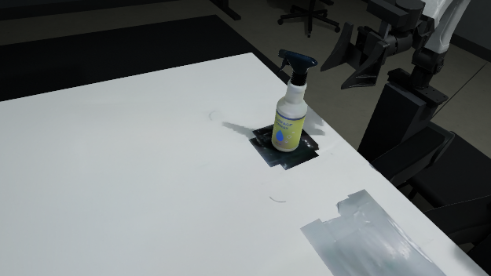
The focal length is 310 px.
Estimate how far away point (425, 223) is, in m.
0.649
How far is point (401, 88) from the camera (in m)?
1.050
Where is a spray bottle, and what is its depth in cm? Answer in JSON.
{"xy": [287, 139], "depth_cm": 73.2}
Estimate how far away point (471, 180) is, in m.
1.159
